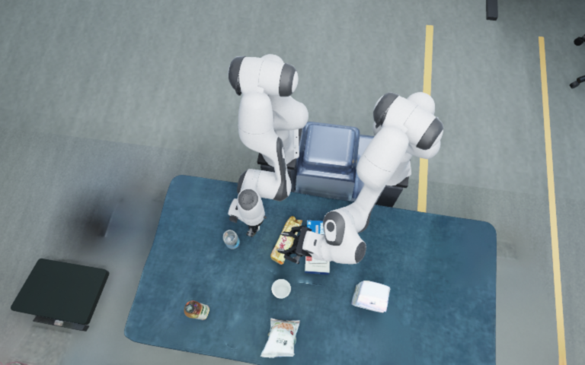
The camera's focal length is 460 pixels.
Question: how far is it the amber drink bottle at (x=203, y=311) to the white snack bag at (x=282, y=334)
A) 0.7 metres
B) 1.0 metres
C) 0.3 metres
D) 0.5 metres
Answer: C) 0.3 metres

Question: Depth reading at the white snack bag at (x=282, y=334)?
A) 1.7 metres
B) 0.9 metres
Answer: A) 1.7 metres

Question: How far is the amber drink bottle at (x=203, y=311) from where the picture was taken?
A) 0.2 metres
B) 1.7 metres
C) 0.9 metres
D) 0.5 metres
Answer: B) 1.7 metres

